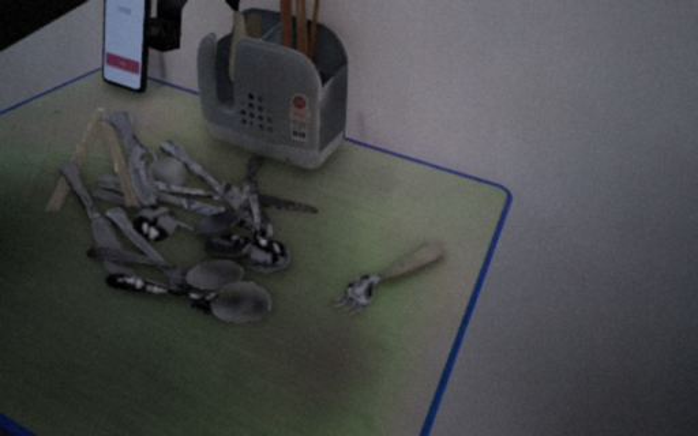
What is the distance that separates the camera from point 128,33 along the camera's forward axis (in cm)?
71.9

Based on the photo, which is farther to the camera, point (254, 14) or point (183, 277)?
point (254, 14)

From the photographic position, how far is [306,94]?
1.834 ft

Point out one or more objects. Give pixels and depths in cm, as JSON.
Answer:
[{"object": "spoon", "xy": [233, 301], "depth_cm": 45.7}, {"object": "grey utensil holder", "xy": [303, 104], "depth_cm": 56.5}, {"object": "fork", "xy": [364, 293], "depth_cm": 47.8}, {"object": "table knife", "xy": [120, 117], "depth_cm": 68.2}]

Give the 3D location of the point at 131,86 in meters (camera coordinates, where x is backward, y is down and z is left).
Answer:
(-0.744, -0.194, 0.321)

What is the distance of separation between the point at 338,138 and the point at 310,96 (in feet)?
0.325

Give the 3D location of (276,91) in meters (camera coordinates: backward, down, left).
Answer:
(-0.570, -0.143, 0.082)

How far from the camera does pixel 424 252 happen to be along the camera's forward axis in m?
0.519

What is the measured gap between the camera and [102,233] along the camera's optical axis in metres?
0.518

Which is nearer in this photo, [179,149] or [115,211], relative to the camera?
[115,211]

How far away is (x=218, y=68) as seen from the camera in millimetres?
647

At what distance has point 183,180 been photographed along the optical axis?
1.947ft

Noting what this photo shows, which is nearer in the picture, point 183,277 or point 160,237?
point 183,277

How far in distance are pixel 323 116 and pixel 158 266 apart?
0.799 feet

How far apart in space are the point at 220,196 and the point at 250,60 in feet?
0.517

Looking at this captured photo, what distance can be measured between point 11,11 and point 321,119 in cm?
50.5

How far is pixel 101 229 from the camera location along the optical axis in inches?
20.55

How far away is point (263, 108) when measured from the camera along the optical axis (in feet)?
1.930
